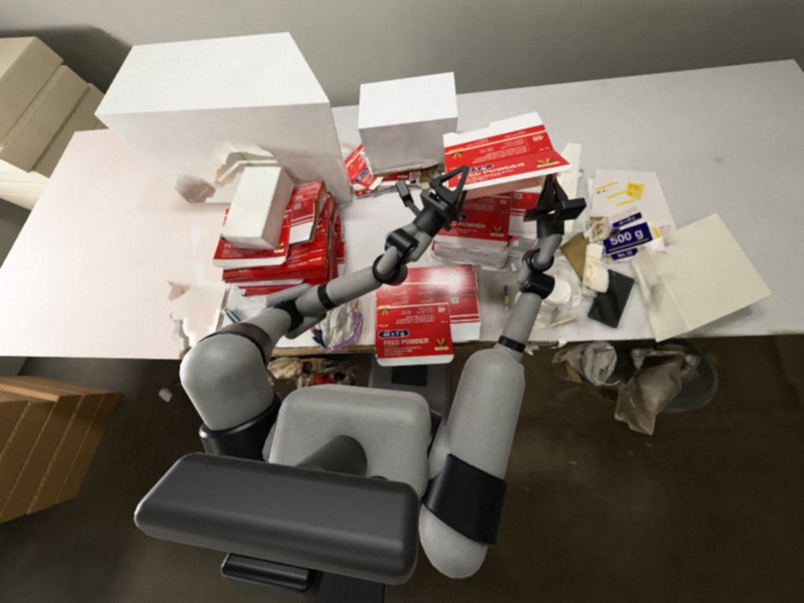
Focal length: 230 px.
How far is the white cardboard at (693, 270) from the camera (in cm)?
62.7
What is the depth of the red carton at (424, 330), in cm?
70.8
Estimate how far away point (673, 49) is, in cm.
109.3
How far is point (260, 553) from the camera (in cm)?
13.5
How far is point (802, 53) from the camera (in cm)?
105.1
